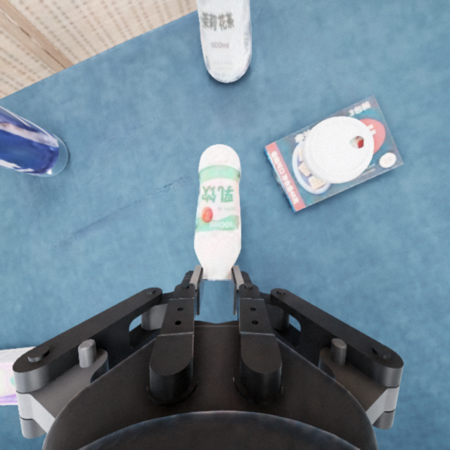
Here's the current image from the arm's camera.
1. Which direction, left or right, aligns the end effector with the white bottle @ (x=225, y=60)?
Right
2. Is the clear bottle @ (x=36, y=143) positioned less than 30 inches from the arm's fingertips? Reply YES or NO.
YES
3. Advance the TCP 3 inches along its approach direction: would it remain short of the white bottle @ (x=225, y=60)? Reply YES or NO.
YES
